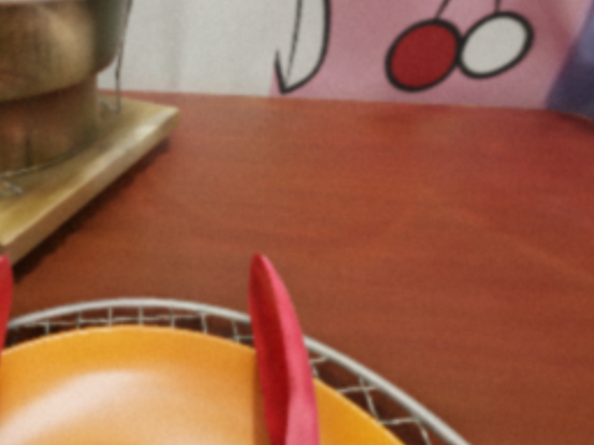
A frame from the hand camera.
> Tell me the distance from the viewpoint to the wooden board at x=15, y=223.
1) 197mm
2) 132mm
1
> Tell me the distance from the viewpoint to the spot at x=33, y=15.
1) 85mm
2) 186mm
2
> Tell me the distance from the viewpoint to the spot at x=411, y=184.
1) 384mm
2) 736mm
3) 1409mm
1
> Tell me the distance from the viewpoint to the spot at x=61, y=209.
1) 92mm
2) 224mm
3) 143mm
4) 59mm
2
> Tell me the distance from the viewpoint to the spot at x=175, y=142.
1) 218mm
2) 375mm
2
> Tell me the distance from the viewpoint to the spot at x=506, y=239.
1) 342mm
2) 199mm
1
